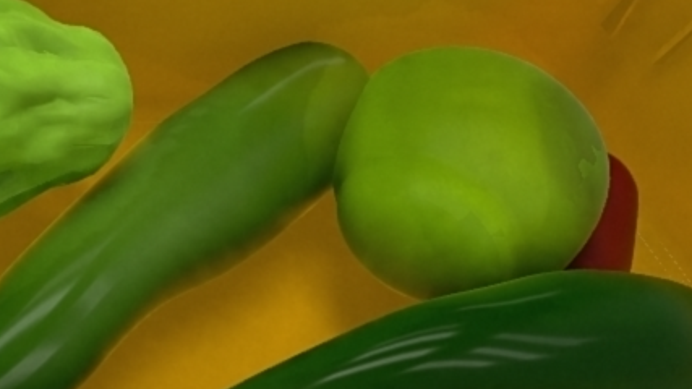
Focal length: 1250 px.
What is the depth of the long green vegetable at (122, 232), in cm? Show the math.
Physical size ≈ 2.3 cm
Edges: (87, 188), (176, 298)
Size in pixels = √((176 - 87)² + (298 - 188)²) = 141 px
Depth = focal length · physical size / size in pixels = 1250 · 2.3 / 141 = 20.4 cm
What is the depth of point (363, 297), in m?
0.251
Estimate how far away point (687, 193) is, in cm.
31.7
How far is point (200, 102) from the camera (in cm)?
22.9
